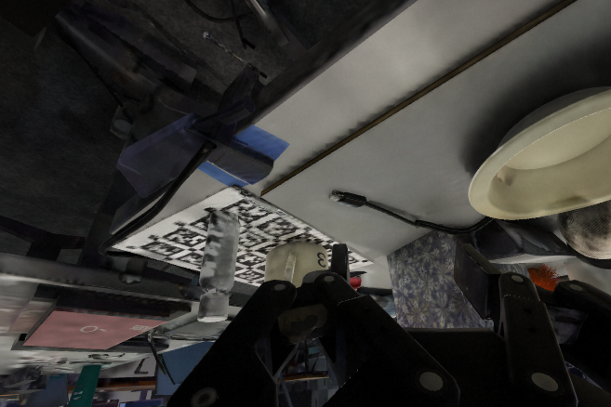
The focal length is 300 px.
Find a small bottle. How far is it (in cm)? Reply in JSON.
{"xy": [218, 240], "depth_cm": 29.4}
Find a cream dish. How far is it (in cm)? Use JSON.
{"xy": [558, 159], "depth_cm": 26.9}
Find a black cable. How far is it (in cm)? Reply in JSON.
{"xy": [349, 197], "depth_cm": 28.5}
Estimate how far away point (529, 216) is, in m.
0.282
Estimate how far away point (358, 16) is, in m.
0.180
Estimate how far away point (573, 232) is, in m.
0.313
